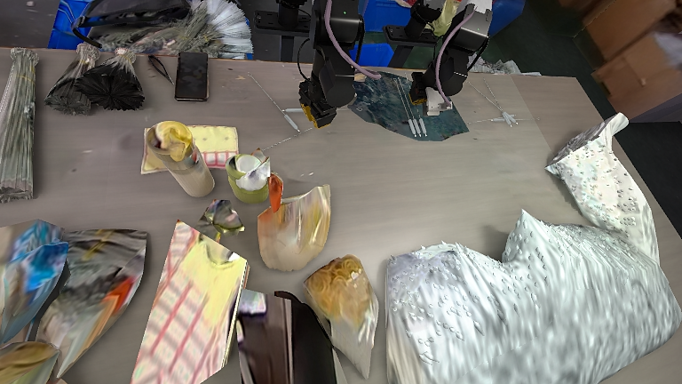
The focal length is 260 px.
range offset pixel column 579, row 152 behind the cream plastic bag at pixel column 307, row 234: 26.0 cm
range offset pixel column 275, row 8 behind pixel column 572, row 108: 78.3 cm
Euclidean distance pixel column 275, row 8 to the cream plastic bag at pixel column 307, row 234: 195.9 cm
